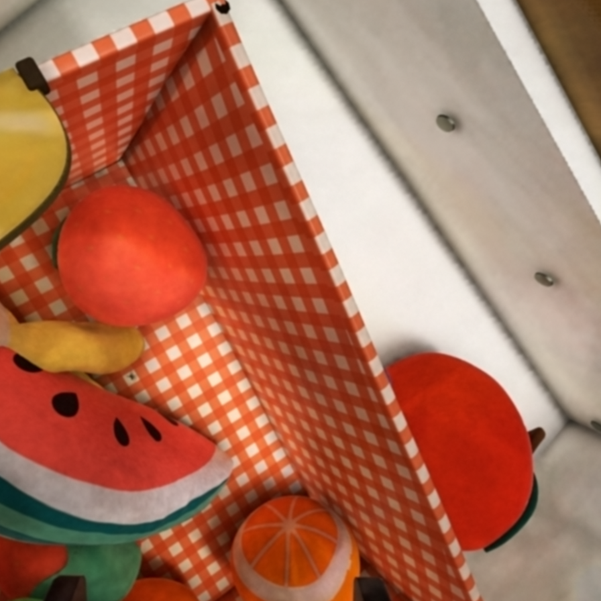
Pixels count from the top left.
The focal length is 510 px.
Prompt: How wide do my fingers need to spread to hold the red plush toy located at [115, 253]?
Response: approx. 0.048 metres

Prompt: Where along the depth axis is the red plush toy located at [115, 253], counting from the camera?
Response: approx. 0.159 metres

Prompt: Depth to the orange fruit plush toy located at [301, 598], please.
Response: approx. 0.202 metres

